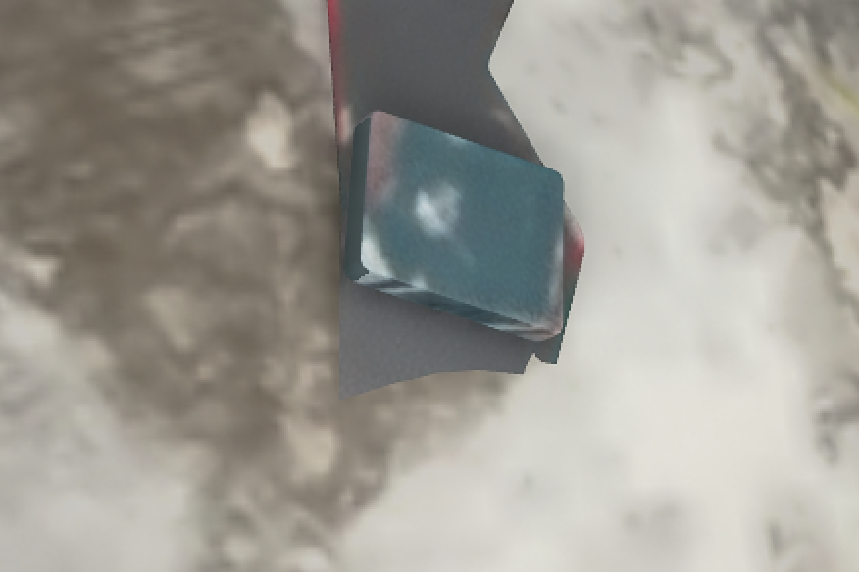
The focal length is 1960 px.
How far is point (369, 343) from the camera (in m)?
0.339
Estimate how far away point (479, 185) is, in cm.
34.9
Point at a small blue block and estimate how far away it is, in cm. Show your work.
Location: (499, 228)
Edge pixels: (349, 190), (562, 261)
Span in the image = sqrt((562 - 349)^2 + (261 - 190)^2) = 225 px
Physical span ≈ 4.1 cm
Depth = focal length * physical span / span in the image = 1960 * 4.1 / 225 = 35.7 cm
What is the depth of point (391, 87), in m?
0.354
